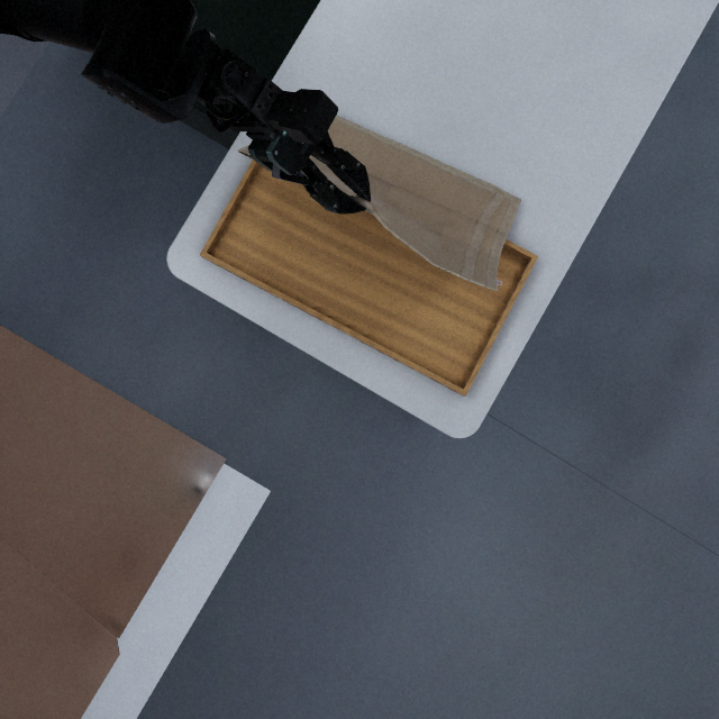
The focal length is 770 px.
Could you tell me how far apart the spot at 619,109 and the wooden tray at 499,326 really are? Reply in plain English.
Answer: Straight-line distance, the spot at 619,109 to the wooden tray at 499,326: 0.43 meters.
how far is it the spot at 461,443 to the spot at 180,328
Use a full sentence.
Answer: The segment joining the spot at 461,443 and the spot at 180,328 has a length of 0.81 meters.
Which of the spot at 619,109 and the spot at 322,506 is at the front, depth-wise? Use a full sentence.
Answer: Looking at the spot at 619,109 and the spot at 322,506, what sits nearer the lens is the spot at 619,109.
